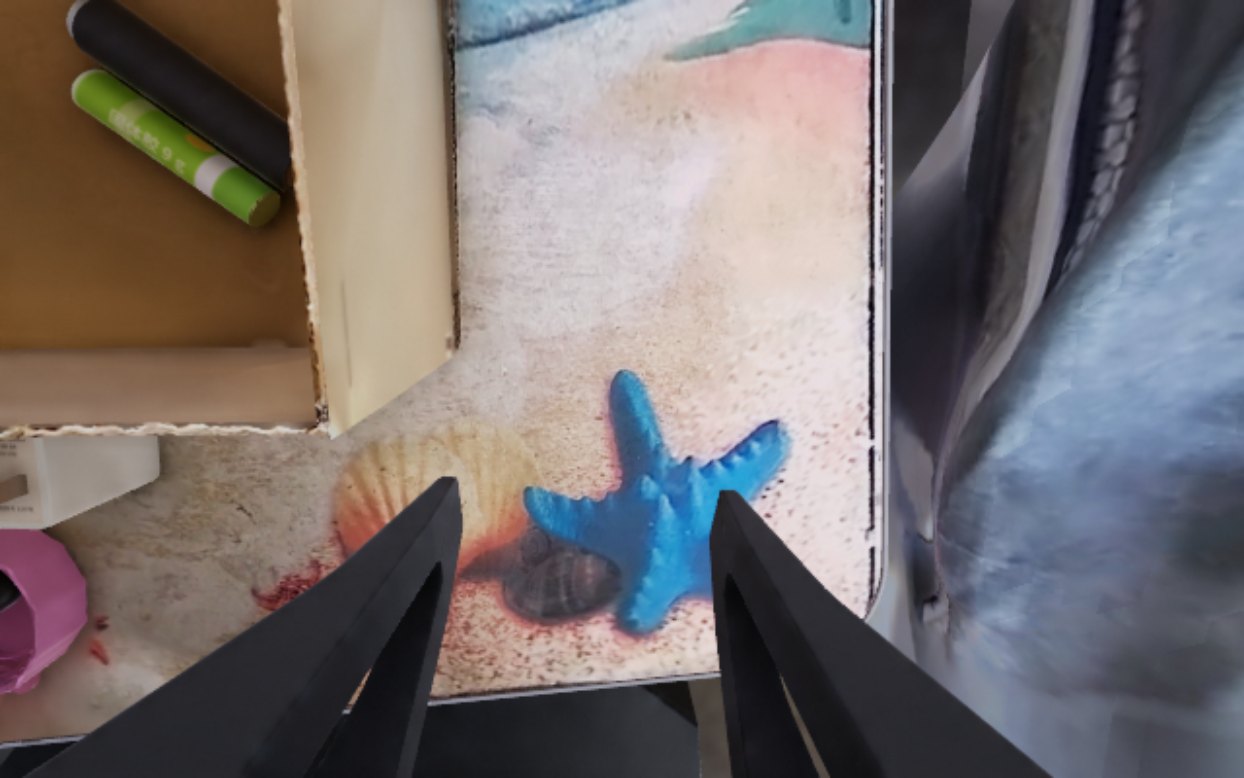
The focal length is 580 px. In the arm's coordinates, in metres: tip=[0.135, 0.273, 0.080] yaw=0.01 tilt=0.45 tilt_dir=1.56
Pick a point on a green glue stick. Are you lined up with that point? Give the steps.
Green glue stick: at (175, 156)
Going straight down, the gripper lands at: (592, 390)
Gap right in the picture: about -0.143 m
Gap up in the picture: about 0.075 m
Picture right, in the arm's axes = (cos(yaw), sin(yaw)) = (cos(0.01), sin(0.01)) = (1.000, 0.010)
Picture up, in the arm's axes = (-sin(yaw), cos(yaw)) = (-0.010, 1.000)
Move = gap right * picture right + gap up * picture up = -0.143 * (1.000, 0.010) + 0.075 * (-0.010, 1.000) = (-0.144, 0.074) m
Goal = tip + move = (0.135, 0.273) + (-0.144, 0.074) = (-0.009, 0.347) m
Length of the move = sqrt((-0.144)^2 + 0.074^2) = 0.162 m
Lined up (within 0.02 m)? 0.162 >= 0.02, so no
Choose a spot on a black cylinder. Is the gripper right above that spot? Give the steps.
Black cylinder: at (86, 20)
Going straight down, the gripper lands at: (592, 390)
Gap right in the picture: about -0.163 m
Gap up in the picture: about 0.114 m
Picture right, in the arm's axes = (cos(yaw), sin(yaw)) = (cos(0.01), sin(0.01)) = (1.000, 0.010)
Picture up, in the arm's axes = (-sin(yaw), cos(yaw)) = (-0.010, 1.000)
Move = gap right * picture right + gap up * picture up = -0.163 * (1.000, 0.010) + 0.114 * (-0.010, 1.000) = (-0.164, 0.112) m
Goal = tip + move = (0.135, 0.273) + (-0.164, 0.112) = (-0.029, 0.385) m
Length of the move = sqrt((-0.164)^2 + 0.112^2) = 0.199 m
Lined up (within 0.02 m)? 0.199 >= 0.02, so no
